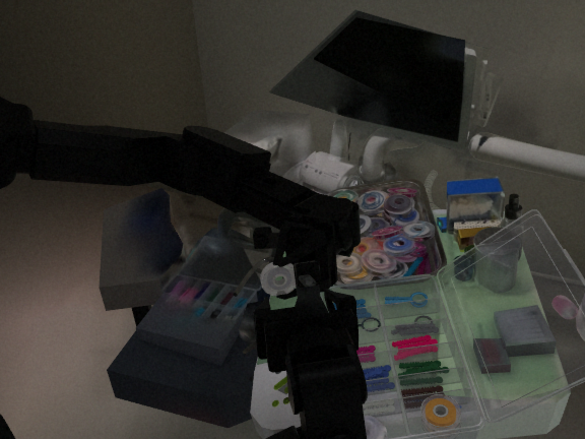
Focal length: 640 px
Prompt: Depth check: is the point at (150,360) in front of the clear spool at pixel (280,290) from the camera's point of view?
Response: no

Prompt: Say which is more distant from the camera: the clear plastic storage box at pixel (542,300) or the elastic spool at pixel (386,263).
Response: elastic spool

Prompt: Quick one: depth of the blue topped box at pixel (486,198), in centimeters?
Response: 109

